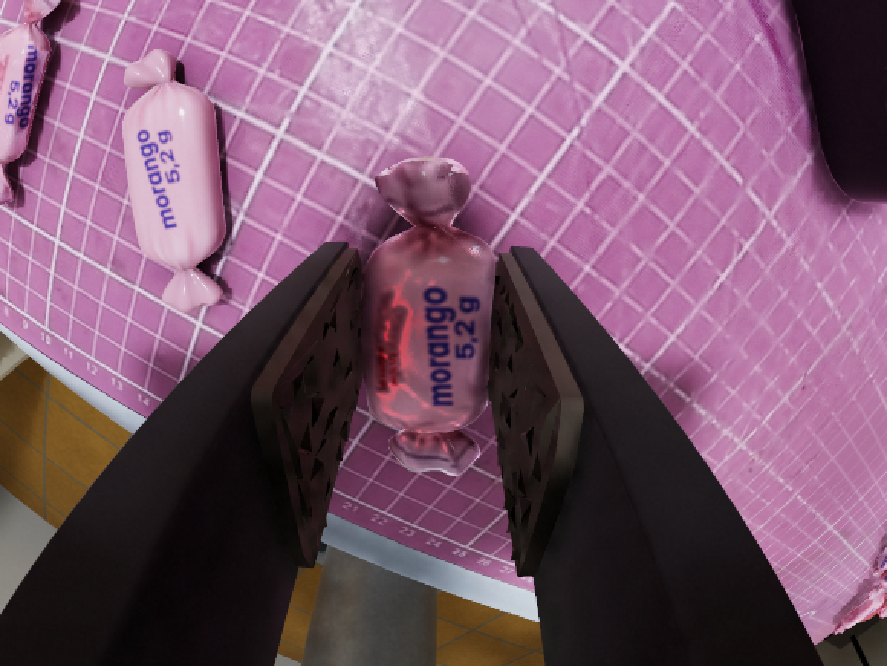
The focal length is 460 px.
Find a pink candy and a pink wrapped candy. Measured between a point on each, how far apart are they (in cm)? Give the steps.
Pink candy: at (435, 271), depth: about 6.5 cm
Pink wrapped candy: at (182, 141), depth: about 7.0 cm
Gap in the image plane: about 5.6 cm
Depth gap = 7.0 - 6.5 = 0.5 cm
Total distance = sqrt(gap in the image plane^2 + depth gap^2) = sqrt(5.6^2 + 0.5^2) = 5.6 cm
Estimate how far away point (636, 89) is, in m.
0.072
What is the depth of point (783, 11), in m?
0.055
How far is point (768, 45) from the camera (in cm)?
6.1
